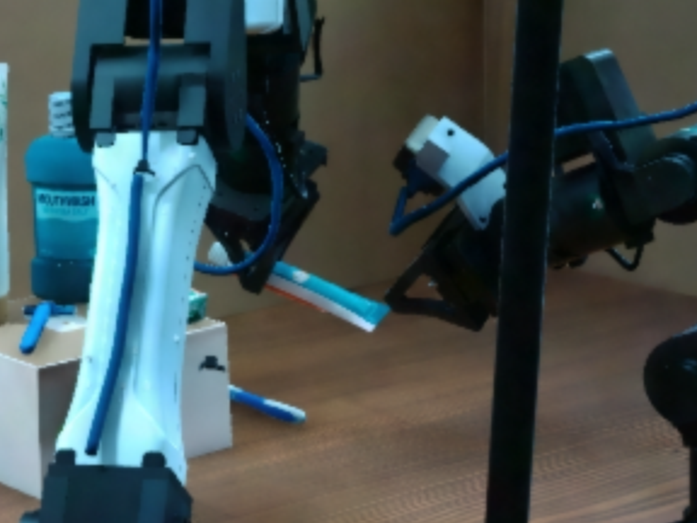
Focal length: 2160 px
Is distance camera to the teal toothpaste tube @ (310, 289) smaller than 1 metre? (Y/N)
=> N.
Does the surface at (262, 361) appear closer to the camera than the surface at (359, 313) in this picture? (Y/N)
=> N.
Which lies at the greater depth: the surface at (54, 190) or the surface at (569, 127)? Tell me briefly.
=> the surface at (54, 190)
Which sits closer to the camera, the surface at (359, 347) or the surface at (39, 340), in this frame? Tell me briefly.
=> The surface at (39, 340), by the look of it.
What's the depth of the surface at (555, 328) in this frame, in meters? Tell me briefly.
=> Its depth is about 2.07 metres.
